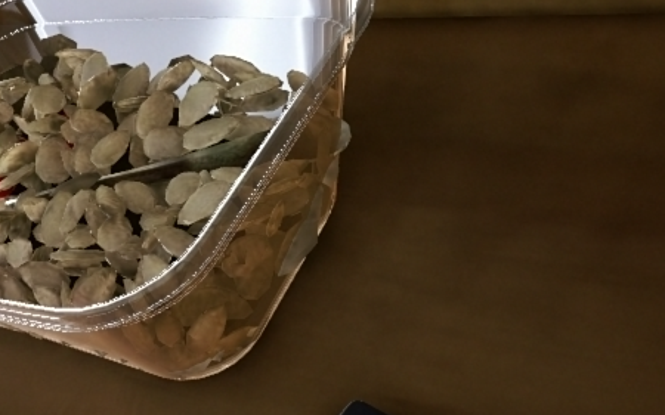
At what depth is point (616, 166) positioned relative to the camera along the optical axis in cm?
24.5

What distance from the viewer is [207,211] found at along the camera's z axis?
227 millimetres

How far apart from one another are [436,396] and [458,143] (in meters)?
0.10

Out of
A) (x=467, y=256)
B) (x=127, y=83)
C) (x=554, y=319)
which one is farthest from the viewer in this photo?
(x=127, y=83)

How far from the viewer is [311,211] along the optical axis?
0.773ft

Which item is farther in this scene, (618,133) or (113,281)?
(618,133)

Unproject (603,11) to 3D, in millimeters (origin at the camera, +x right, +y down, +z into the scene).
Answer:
(98, -72, 298)

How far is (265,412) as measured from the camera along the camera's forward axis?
8.44 inches

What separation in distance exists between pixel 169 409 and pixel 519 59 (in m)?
0.18

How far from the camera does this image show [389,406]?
20.6cm

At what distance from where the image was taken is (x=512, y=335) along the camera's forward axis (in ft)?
0.70

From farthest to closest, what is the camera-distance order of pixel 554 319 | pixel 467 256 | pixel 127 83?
pixel 127 83 > pixel 467 256 > pixel 554 319

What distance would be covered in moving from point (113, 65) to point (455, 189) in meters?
0.14

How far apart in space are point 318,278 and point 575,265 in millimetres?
74

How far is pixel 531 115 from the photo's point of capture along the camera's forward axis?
10.66 inches

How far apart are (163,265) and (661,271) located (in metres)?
0.13

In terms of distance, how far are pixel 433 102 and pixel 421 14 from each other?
0.191 ft

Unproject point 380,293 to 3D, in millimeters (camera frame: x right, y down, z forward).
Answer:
(14, 25, 234)

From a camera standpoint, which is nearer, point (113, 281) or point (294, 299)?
point (113, 281)

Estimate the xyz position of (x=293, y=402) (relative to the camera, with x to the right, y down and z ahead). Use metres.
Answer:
(-0.011, 0.054, 0.214)

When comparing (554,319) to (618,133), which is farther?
(618,133)

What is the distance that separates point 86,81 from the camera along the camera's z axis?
271 mm

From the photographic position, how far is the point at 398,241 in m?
0.25
